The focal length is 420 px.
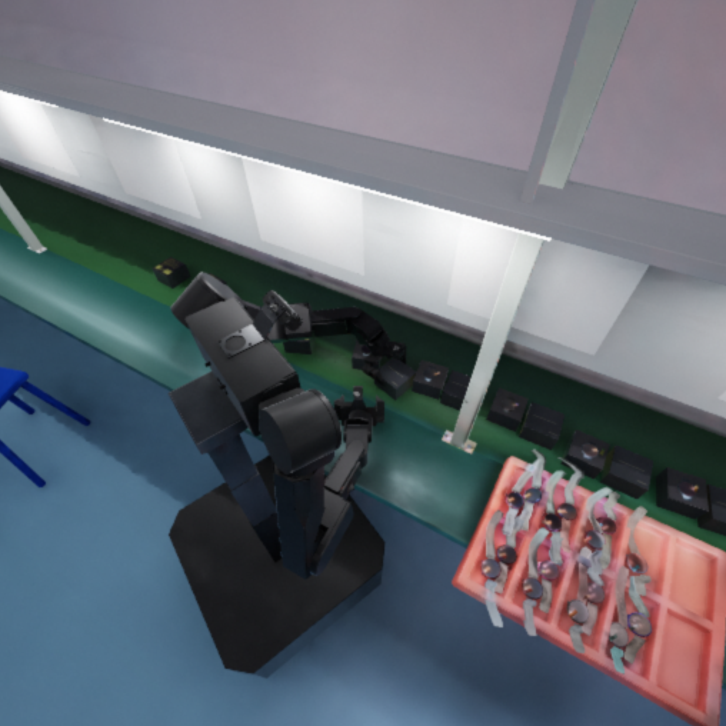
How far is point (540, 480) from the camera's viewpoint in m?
1.124

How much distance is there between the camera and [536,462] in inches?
46.01

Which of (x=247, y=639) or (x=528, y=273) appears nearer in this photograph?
(x=528, y=273)

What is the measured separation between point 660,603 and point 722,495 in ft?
1.111

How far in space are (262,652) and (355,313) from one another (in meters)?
1.063

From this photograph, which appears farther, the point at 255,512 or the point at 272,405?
the point at 255,512

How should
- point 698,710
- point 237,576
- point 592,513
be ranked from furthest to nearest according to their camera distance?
point 237,576 → point 592,513 → point 698,710

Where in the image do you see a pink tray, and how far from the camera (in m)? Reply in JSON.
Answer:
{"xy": [695, 689], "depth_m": 0.861}

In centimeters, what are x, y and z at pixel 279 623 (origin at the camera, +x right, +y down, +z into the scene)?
(-26.4, 81.9, 132.6)

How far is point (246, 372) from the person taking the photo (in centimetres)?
75.9

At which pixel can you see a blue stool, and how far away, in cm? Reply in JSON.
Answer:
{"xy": [10, 378], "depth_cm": 173.8}

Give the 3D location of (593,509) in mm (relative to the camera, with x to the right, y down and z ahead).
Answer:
(585, 372, 1077)

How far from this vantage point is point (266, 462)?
1.682m

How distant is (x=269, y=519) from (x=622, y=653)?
885 millimetres

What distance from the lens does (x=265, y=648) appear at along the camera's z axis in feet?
4.219

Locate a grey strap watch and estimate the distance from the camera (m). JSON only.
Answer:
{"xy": [532, 589], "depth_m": 0.970}

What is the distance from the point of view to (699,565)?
101.0 cm

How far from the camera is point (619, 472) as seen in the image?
1.110 meters

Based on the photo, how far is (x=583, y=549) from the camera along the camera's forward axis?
102.0cm

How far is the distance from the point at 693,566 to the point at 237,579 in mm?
1292
